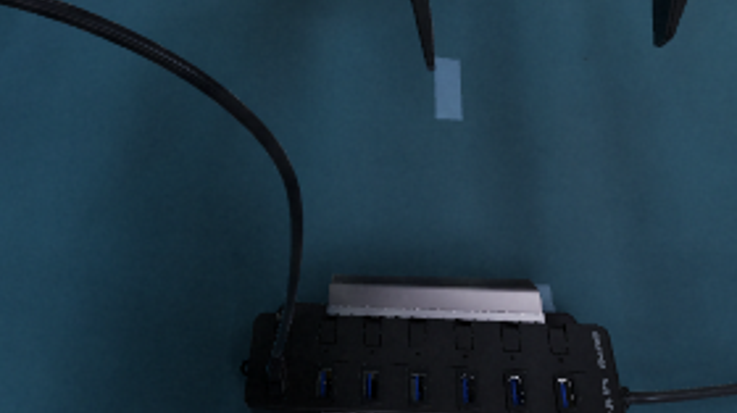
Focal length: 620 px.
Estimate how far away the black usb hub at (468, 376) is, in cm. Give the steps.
Physical size ≈ 16.6 cm
Endpoints: (240, 367), (618, 383)
Size in pixels = √((618 − 240)² + (383 − 367)²) = 378 px
Depth = focal length × physical size ÷ size in pixels = 620 × 16.6 ÷ 378 = 27.2 cm
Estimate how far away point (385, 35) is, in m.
0.476
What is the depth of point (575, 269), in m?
0.362
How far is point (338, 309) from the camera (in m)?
0.297
